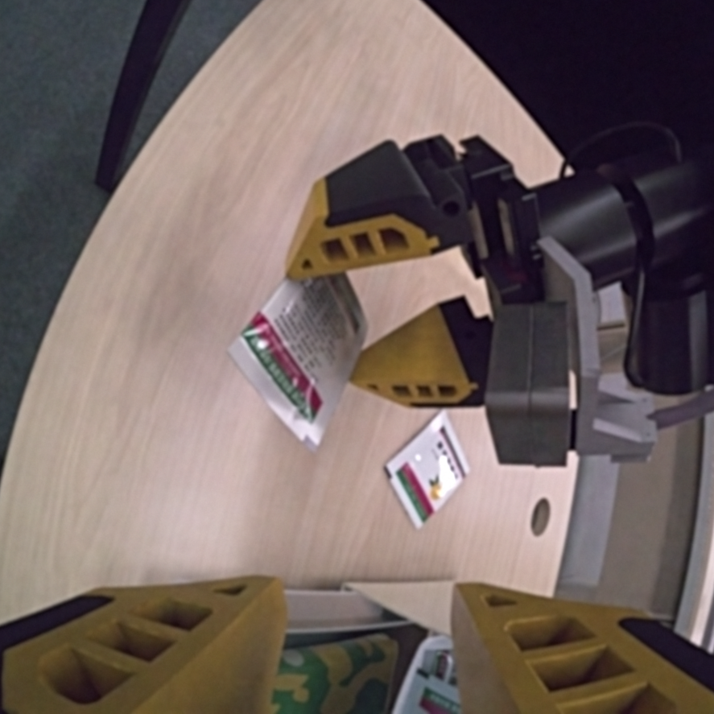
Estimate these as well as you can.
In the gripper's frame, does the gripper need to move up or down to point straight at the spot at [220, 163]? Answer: up
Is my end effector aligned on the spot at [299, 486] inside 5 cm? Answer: no
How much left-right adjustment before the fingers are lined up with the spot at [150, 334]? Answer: left 13.4 cm
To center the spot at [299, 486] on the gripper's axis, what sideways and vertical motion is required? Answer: left 5.9 cm, down 8.0 cm
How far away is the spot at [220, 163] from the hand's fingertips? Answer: approx. 26.6 cm
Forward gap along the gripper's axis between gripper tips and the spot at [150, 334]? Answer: approx. 14.6 cm
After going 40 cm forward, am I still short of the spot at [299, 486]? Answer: no
